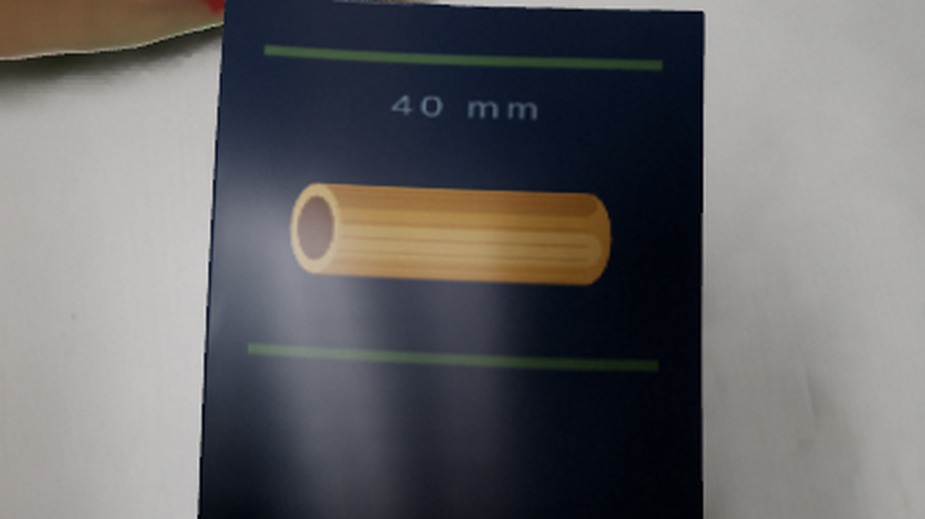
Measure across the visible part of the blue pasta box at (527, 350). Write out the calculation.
Actual size ≈ 7.1 cm
Edges: (204, 350), (702, 350)
Size in pixels = 702 − 204 = 498 px
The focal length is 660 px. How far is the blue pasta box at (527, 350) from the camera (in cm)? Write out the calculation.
Depth = focal length × actual size ÷ size in pixels = 660 × 7.1 ÷ 498 = 9.4 cm
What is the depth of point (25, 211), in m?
0.237
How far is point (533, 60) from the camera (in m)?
0.099
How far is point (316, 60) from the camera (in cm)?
9.9
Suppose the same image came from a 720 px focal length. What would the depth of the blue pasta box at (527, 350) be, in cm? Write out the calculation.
Depth = focal length × actual size ÷ size in pixels = 720 × 7.1 ÷ 498 = 10.3 cm
